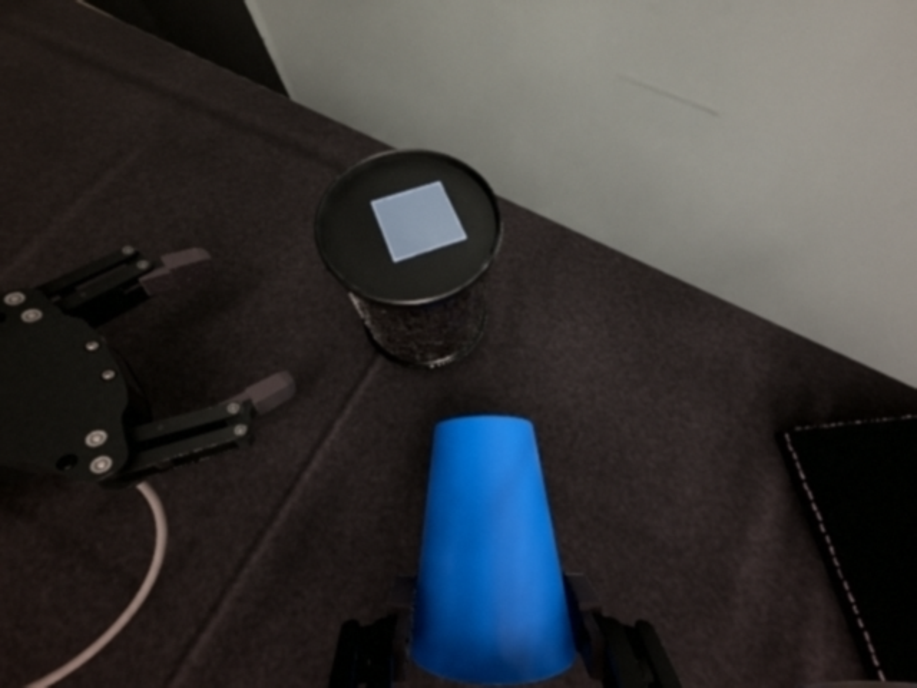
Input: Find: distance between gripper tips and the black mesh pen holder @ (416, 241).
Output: 15 centimeters.
